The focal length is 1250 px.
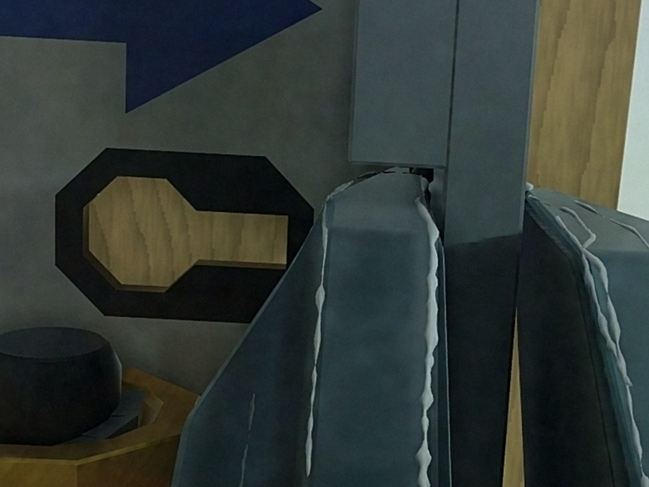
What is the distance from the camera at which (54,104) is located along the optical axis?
0.144m

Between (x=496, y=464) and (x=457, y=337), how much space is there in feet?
0.034

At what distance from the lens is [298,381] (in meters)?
0.079

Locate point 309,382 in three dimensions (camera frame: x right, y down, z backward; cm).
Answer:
(-0.1, 0.9, -7.8)

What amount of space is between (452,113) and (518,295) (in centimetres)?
2.3

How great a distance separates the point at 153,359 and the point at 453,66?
0.073 m

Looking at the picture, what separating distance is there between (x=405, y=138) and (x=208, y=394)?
24mm

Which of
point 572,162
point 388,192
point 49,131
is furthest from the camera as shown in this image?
point 572,162

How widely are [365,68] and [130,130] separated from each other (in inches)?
2.40

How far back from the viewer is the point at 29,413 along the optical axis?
0.371 ft

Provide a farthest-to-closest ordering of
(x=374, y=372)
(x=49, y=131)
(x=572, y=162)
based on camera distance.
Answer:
(x=572, y=162) > (x=49, y=131) > (x=374, y=372)

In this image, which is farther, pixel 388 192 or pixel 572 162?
pixel 572 162

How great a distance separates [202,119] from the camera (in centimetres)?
14.4

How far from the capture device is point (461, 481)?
9.5 centimetres

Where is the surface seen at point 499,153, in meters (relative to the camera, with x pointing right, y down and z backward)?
(0.013, -0.007, -0.089)

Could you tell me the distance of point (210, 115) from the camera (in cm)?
14.4

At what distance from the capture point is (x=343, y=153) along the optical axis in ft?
0.472

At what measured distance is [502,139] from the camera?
0.293ft

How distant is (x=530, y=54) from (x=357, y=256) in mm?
20

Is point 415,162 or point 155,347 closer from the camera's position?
point 415,162

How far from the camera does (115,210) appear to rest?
0.627 ft

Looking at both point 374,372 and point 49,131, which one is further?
point 49,131

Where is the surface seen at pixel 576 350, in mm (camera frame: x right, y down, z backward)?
(16, 7, -78)
